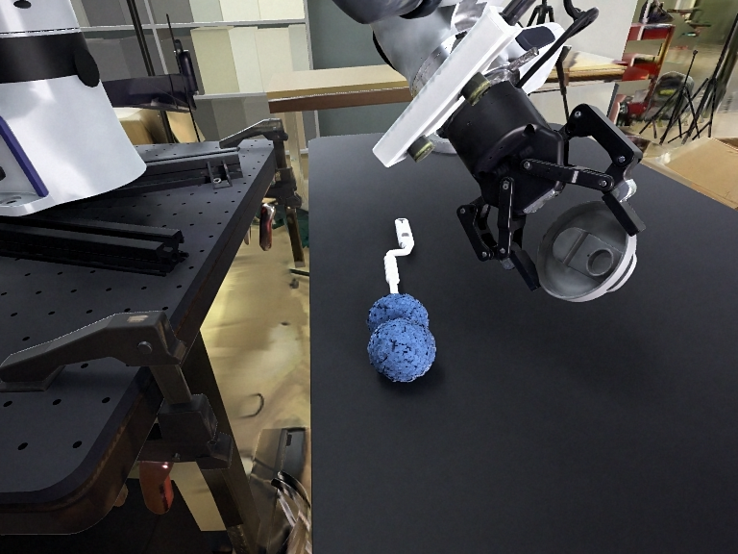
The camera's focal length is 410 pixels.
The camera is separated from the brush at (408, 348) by 35.4 centimeters.
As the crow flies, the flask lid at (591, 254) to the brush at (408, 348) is 16.6 centimeters.
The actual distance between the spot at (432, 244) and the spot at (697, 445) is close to 36.6 centimeters.
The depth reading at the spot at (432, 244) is 59.5 centimeters.
